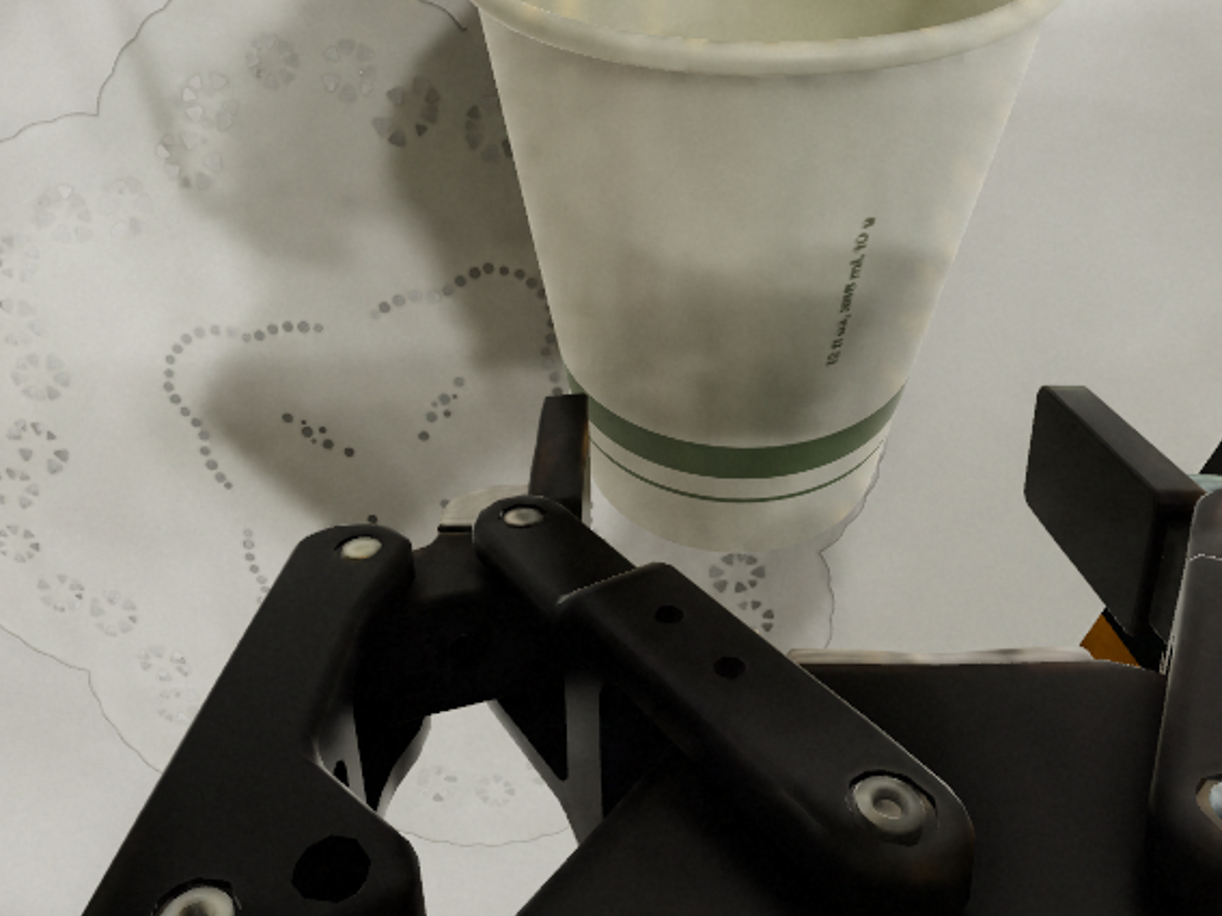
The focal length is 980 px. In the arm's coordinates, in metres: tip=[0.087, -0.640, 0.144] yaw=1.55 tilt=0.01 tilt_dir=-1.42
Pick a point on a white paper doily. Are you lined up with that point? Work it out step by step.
White paper doily: at (287, 156)
Spot straight below the gripper: (751, 309)
Offset right in the picture: about -0.107 m
Offset up in the picture: about 0.037 m
Picture right, in the arm's axes = (cos(yaw), sin(yaw)) = (cos(1.55), sin(1.55)) = (0.021, 1.000)
Picture up, in the arm's axes = (-sin(yaw), cos(yaw)) = (-1.000, 0.021)
Move = offset right * picture right + offset up * picture up = -0.107 * (0.021, 1.000) + 0.037 * (-1.000, 0.021) = (-0.039, -0.106) m
New position = tip + move = (0.087, -0.640) + (-0.039, -0.106) = (0.048, -0.746) m
Distance to move = sqrt((-0.039)^2 + (-0.106)^2) = 0.113 m
Lined up (within 0.02 m)? 0.113 >= 0.02, so no
